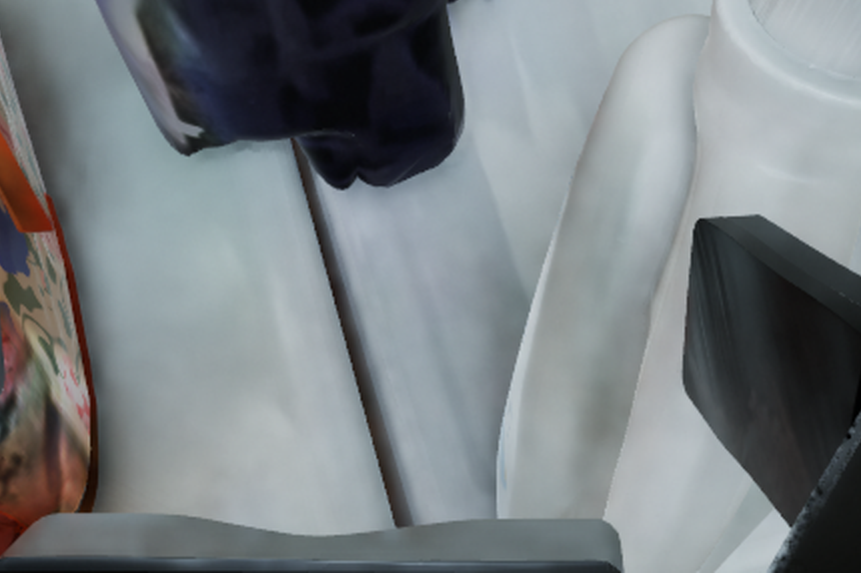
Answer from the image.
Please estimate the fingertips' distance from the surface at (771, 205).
14.2 centimetres.
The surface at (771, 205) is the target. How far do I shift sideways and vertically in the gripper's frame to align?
Right by 9.9 centimetres, down by 1.6 centimetres.
